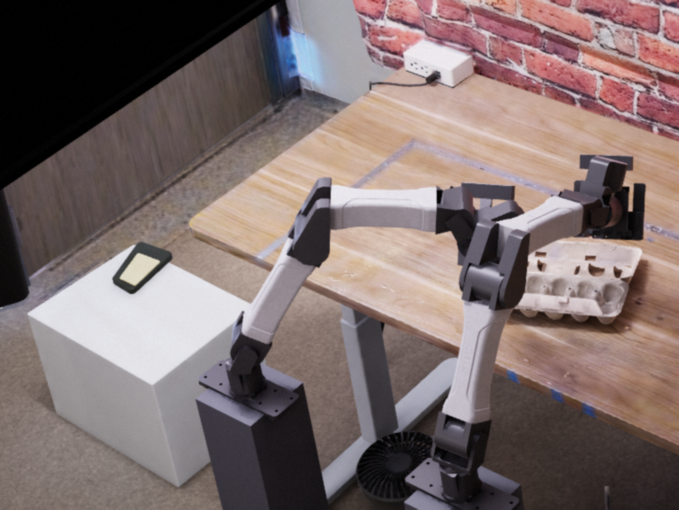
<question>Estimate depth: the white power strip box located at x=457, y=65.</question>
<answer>4.64 m</answer>
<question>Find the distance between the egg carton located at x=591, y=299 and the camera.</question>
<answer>3.91 m</answer>
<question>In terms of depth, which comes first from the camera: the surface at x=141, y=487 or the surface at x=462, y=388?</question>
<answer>The surface at x=462, y=388</answer>
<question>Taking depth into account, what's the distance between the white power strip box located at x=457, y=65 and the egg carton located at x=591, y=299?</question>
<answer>0.90 m</answer>
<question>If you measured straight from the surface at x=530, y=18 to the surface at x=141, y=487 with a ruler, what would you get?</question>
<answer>1.46 m</answer>
